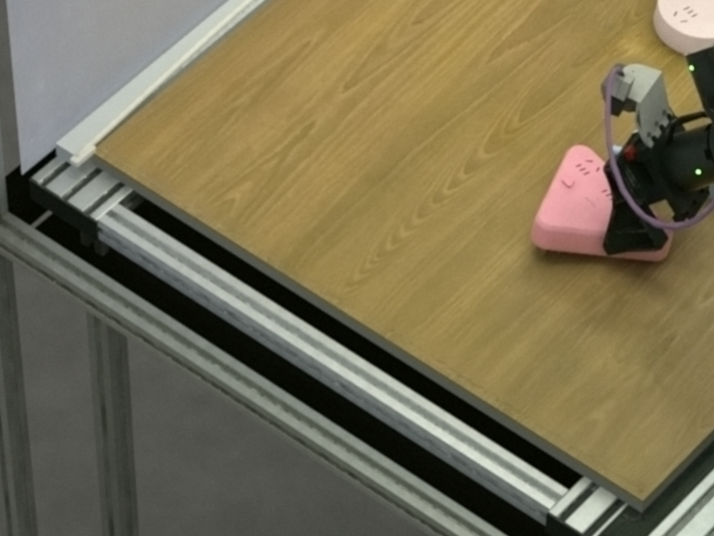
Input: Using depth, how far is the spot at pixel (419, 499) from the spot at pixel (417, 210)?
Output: Around 0.33m
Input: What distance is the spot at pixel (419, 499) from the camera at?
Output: Around 3.64m
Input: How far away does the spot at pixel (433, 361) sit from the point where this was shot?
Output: Around 3.69m
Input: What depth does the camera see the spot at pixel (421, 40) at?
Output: Around 3.97m
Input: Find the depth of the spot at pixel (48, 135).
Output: Around 3.86m
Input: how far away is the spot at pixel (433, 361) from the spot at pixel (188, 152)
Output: Around 0.36m
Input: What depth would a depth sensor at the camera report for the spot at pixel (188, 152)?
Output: Around 3.87m
